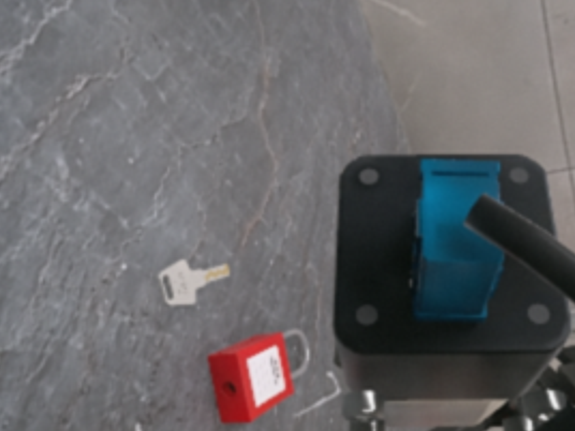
**please estimate depth for the red padlock near column 247, row 387**
29 centimeters

**Is the spot at column 275, row 221 at less than 70 centimeters from the camera? (yes/no)**
yes

**How much distance separates the camera from the spot at column 331, row 129?**
49 centimeters

**What's the straight distance from the spot at column 275, row 221 over to the spot at column 567, row 24?**
45 centimeters

**Give me the range from the camera to the spot at column 468, row 88.**
68 centimeters

**Checking: how far is the spot at column 447, row 198 from my camera right now?**
6 centimeters

**which one closer to camera, the spot at column 106, row 93 or the spot at column 56, row 309?**
the spot at column 56, row 309

**At what distance from the camera does the spot at column 567, row 24 appear?**
60 centimeters

